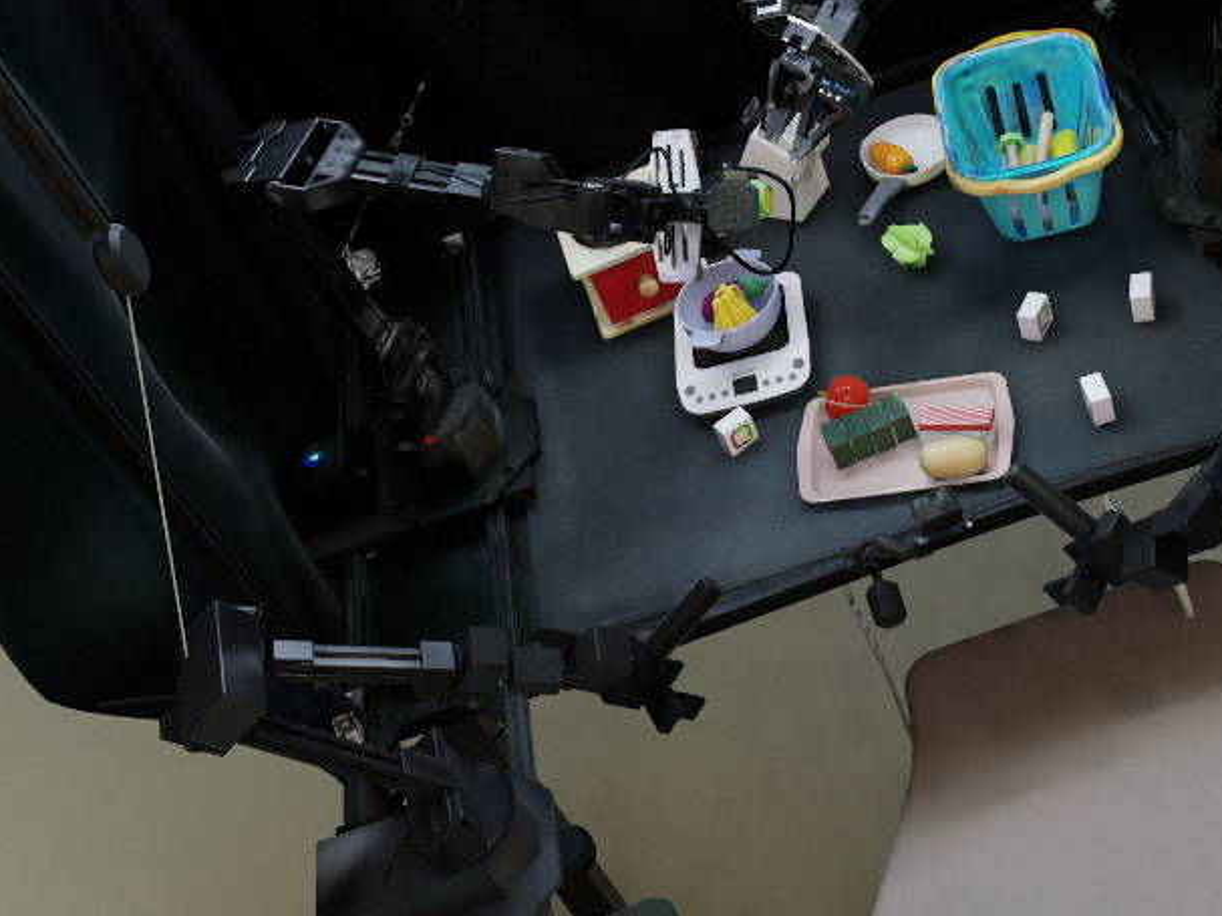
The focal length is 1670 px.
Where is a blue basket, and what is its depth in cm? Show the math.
Location: (1065, 49)
Endpoints: (944, 155), (1117, 112)
Apparent size = sqrt((1117 - 944)^2 + (155 - 112)^2) = 178 px
Real size ≈ 19.2 cm
Depth = focal length * real size / apparent size = 1670 * 19.2 / 178 = 180.1 cm
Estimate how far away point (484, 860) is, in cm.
143.6
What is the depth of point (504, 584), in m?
1.75
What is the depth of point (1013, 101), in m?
2.00
